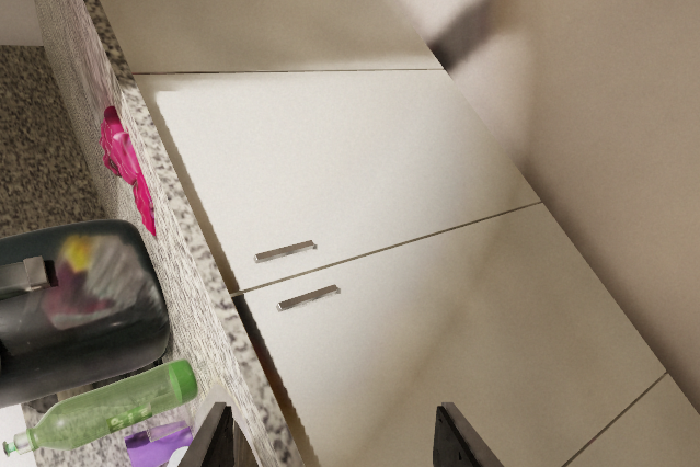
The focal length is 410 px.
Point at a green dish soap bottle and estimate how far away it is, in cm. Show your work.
Pixel: (101, 419)
Edges: (102, 387), (120, 430)
Size in pixels = √((120 - 102)² + (430 - 387)²) = 47 px
True size ≈ 7.9 cm
Distance from the camera = focal length · true size / size in pixels = 410 · 7.9 / 47 = 68.9 cm
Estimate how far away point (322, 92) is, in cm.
82.8
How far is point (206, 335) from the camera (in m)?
0.578
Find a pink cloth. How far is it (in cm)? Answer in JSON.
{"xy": [111, 125], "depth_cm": 67.1}
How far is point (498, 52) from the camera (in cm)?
102.1
